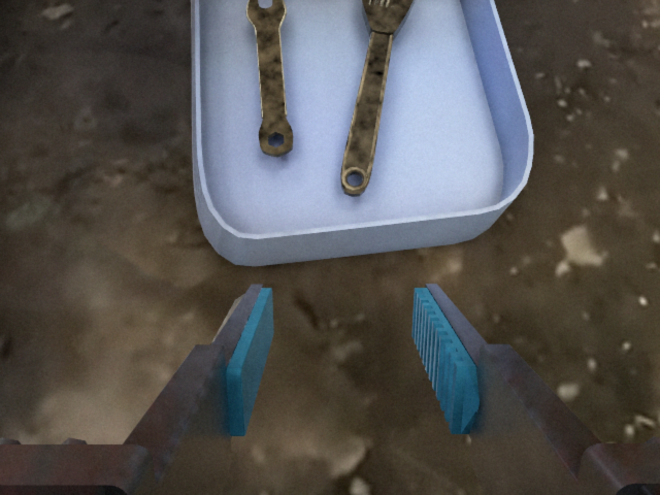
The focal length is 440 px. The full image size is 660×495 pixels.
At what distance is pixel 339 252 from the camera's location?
242 mm

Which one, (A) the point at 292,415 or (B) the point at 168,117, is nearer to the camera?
(A) the point at 292,415

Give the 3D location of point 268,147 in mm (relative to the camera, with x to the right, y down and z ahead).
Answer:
(-35, -56, 246)

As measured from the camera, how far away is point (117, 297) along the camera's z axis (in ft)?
0.805

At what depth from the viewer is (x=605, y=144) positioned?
273mm

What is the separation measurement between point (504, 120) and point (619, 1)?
0.476ft

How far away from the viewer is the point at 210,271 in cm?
25.0

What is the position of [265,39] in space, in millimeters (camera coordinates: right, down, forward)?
(-39, -127, 268)

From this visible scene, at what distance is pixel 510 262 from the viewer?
0.824 ft

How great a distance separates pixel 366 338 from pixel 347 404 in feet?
0.117

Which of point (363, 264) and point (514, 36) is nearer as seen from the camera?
point (363, 264)

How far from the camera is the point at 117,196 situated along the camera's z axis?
0.263 m

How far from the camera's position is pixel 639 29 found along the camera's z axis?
0.979 ft

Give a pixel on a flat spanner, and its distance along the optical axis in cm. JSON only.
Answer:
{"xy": [270, 108], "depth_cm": 25.4}

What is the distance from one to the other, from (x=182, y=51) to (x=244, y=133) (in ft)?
0.263

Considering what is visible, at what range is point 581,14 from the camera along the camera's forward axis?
30.2 centimetres

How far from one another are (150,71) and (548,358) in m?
0.300

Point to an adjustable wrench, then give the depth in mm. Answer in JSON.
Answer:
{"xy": [376, 61], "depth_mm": 260}

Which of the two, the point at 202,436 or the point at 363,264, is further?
the point at 363,264
